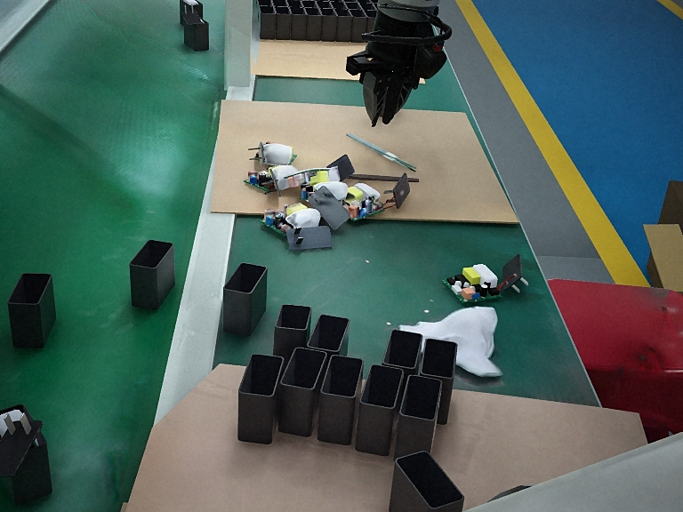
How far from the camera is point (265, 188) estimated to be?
1.145 meters

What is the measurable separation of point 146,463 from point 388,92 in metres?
0.708

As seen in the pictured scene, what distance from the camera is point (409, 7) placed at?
113.4cm

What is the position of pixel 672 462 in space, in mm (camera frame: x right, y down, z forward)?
(28, 17, 76)

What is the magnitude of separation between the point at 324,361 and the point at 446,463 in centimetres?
12.9

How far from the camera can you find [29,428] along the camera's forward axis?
25.96 inches

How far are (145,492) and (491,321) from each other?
372 mm

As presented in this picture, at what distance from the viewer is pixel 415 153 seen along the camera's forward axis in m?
1.292

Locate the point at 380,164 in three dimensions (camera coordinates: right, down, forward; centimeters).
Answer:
(5.3, -12.6, 125.1)

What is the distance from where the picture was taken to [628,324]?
1.498 meters

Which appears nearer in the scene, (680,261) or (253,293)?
(253,293)

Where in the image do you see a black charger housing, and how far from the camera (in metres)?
(249,311), 0.865 metres

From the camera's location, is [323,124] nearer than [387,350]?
No

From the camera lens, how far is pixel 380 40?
3.685 ft

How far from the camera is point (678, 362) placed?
55.56 inches

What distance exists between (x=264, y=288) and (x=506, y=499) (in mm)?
824

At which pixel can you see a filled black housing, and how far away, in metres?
(28,442), 0.651 metres

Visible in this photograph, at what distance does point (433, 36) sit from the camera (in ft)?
3.618

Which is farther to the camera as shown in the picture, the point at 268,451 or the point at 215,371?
the point at 215,371
